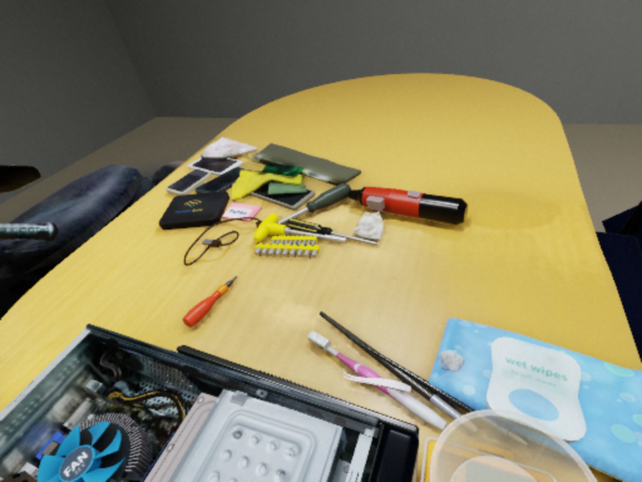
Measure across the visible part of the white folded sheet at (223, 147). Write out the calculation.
Real size ≈ 12.4 cm
Edges: (205, 149), (250, 145)
Size in the image = √((250 − 205)² + (149 − 145)²) = 45 px
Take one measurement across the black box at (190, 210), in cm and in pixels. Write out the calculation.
Real size ≈ 13.1 cm
Edges: (163, 213), (225, 207)
Size in the image = √((225 − 163)² + (213 − 207)²) = 62 px
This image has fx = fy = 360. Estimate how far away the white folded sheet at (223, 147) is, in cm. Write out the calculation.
Depth = focal length × real size ÷ size in the image = 360 × 12.4 ÷ 45 = 99.2 cm
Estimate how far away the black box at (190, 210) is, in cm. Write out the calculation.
Depth = focal length × real size ÷ size in the image = 360 × 13.1 ÷ 62 = 76.1 cm
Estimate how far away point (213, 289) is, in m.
0.569
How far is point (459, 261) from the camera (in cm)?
53.4
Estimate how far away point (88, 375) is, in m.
0.422
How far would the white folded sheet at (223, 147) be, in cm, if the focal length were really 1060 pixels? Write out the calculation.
Depth = focal length × real size ÷ size in the image = 1060 × 12.4 ÷ 45 = 292.1 cm
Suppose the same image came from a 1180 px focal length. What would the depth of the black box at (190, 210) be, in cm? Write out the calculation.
Depth = focal length × real size ÷ size in the image = 1180 × 13.1 ÷ 62 = 249.3 cm
